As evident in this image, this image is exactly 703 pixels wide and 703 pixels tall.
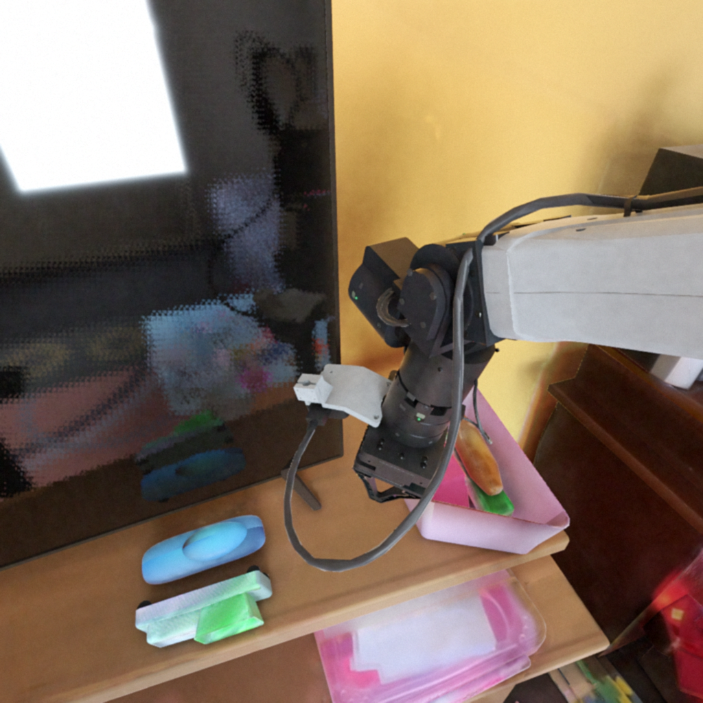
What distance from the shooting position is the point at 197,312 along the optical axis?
1.222ft

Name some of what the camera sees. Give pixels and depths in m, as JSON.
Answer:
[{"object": "pale blue toy car", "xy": [192, 550], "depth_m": 0.449}]

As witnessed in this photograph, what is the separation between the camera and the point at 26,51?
245mm

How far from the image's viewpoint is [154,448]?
0.436m

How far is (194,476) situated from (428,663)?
13.62 inches

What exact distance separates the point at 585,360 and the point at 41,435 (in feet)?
2.799

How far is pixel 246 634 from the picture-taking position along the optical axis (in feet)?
1.376

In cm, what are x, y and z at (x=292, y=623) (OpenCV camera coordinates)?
(-6.0, 27.5, 42.7)

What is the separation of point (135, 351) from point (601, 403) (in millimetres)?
796

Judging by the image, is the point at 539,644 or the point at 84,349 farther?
the point at 539,644

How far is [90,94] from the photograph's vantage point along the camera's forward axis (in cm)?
26.6

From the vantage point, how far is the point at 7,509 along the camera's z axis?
1.338 feet

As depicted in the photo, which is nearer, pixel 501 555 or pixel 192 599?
pixel 192 599

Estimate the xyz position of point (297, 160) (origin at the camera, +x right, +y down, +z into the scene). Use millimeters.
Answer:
(-43, -152, 336)

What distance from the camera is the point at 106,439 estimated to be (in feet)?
1.336

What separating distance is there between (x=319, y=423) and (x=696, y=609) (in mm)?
964

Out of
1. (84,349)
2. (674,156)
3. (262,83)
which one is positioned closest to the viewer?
(262,83)

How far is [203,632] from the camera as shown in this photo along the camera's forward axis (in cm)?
39.4
